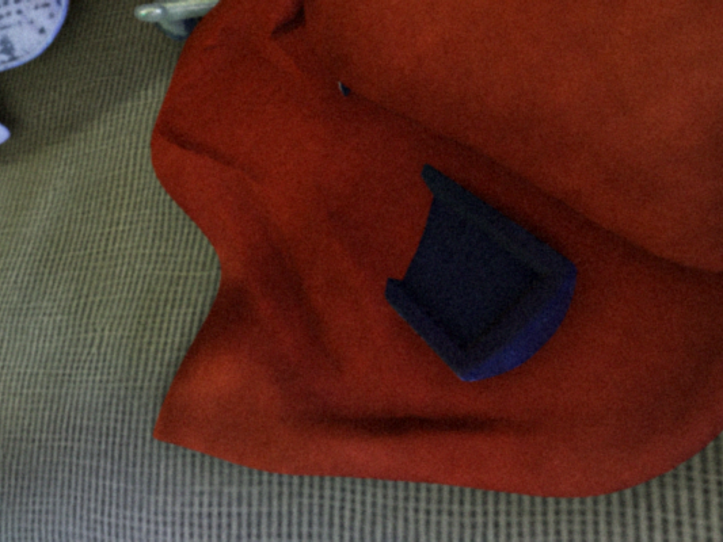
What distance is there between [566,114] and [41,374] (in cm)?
32.9

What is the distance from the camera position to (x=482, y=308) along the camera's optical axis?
26.6 cm

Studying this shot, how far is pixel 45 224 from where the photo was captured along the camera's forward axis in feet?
1.54

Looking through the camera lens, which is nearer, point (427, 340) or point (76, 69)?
point (427, 340)

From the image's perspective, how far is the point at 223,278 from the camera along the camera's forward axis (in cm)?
36.7

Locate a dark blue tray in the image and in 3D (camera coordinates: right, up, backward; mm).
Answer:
(472, 271), at (43, 0, -276)

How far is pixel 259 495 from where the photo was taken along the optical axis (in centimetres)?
34.6

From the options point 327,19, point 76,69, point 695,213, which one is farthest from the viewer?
point 76,69

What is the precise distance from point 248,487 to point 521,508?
130 mm

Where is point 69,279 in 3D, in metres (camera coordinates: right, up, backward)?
(-0.175, -0.005, -0.438)

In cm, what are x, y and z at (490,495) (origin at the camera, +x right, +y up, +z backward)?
(5.5, -9.6, -30.9)

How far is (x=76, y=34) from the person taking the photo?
20.52 inches

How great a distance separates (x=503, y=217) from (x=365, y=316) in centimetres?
6.7

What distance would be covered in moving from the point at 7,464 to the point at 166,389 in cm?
11.9

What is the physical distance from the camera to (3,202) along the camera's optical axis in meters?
0.50

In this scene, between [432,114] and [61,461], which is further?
[61,461]

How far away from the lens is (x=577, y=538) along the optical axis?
0.29 meters

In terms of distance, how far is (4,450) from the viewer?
418mm
